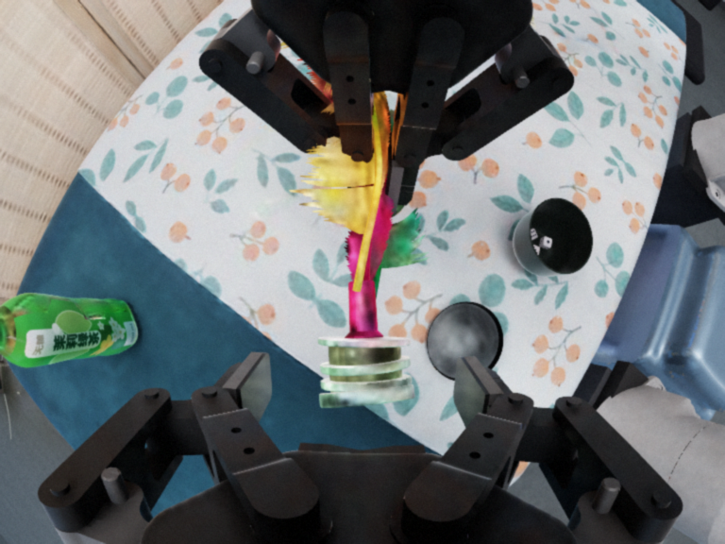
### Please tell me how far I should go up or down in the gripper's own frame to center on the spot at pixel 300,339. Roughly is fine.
The up/down offset of the spot at pixel 300,339 from the tool axis, in the gripper's frame, is 0.06 m down.

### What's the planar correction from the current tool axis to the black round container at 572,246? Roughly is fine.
It's 0.23 m to the right and 0.04 m up.

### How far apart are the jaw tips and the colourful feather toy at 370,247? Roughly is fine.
That's about 0.05 m.

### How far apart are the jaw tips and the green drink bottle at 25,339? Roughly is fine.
That's about 0.27 m.

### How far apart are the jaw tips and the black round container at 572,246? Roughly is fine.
That's about 0.31 m.

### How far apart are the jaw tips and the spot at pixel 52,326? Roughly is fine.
That's about 0.28 m.

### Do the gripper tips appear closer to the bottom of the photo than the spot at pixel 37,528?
No.

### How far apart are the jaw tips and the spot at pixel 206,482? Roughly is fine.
That's about 0.35 m.

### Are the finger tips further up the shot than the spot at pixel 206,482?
Yes.

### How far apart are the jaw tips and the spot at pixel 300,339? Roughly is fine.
That's about 0.23 m.

